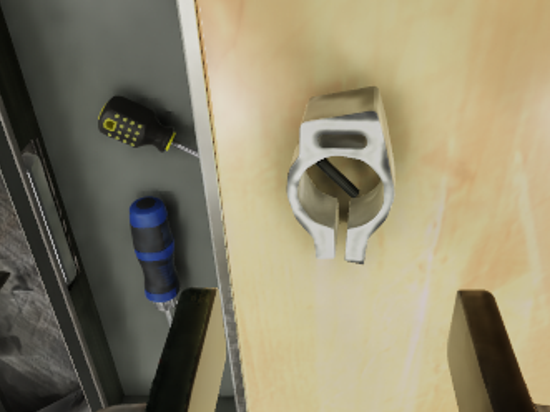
left or right of the jaws: the yellow black screwdriver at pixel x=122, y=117
Answer:
To bring the tool in line with the yellow black screwdriver, nudge it left.
Would the gripper still be short of the yellow black screwdriver after advancing 50cm in the direction it points? Yes or no?
Answer:
no
Sideways, where's the spot at pixel x=223, y=142 compared to the fingertips? Round it.
Answer:
Laterally, the spot at pixel x=223, y=142 lies away from the gripper tips by 3cm left.
What distance along the pointing axis separates the jaws from the silver round clamp at x=356, y=128? Round it.
Answer:
The forward distance from the fingertips along the tool axis to the silver round clamp at x=356, y=128 is 4cm.
Find the distance between the spot at pixel x=223, y=142 and the camera. Round it.
Answer:
The camera sees the spot at pixel x=223, y=142 at a depth of 17cm.
